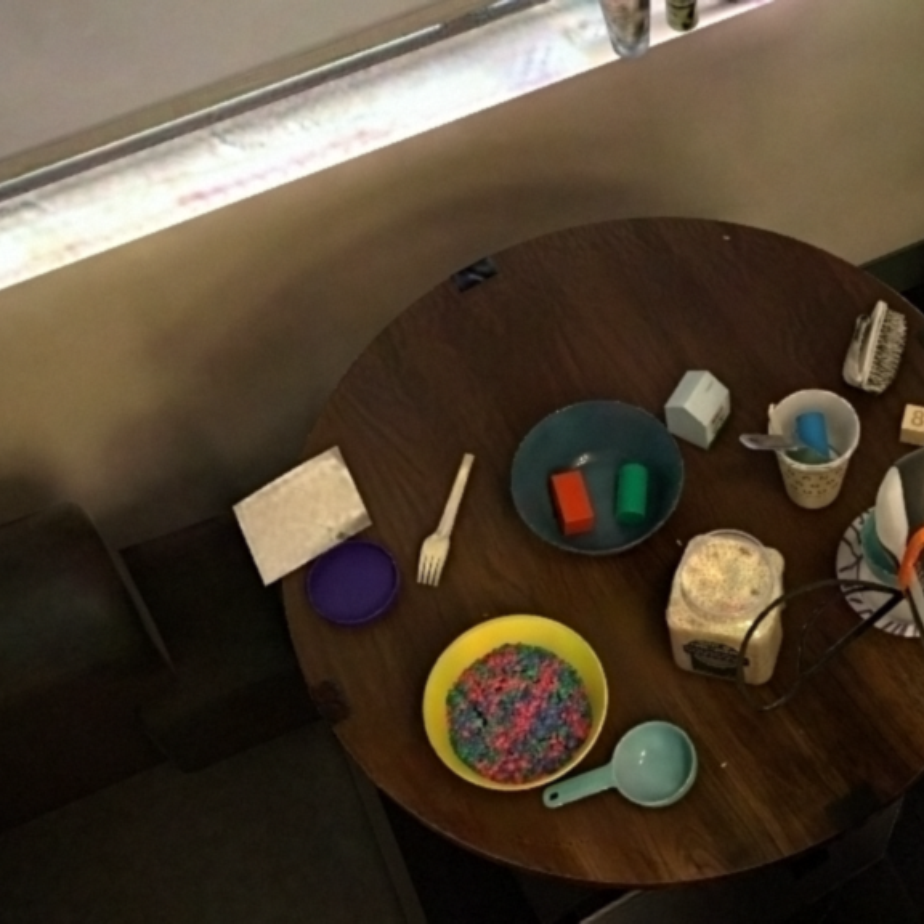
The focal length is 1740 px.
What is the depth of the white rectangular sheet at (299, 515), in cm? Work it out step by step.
True size ≈ 12.6 cm
Edge pixels: (248, 545), (354, 484)
Size in the image = sqrt((354 - 248)^2 + (545 - 484)^2) = 122 px
Depth = focal length * true size / size in the image = 1740 * 12.6 / 122 = 179.7 cm
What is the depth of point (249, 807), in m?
2.413
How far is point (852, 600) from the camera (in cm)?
170.4
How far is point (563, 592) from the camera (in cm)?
176.5
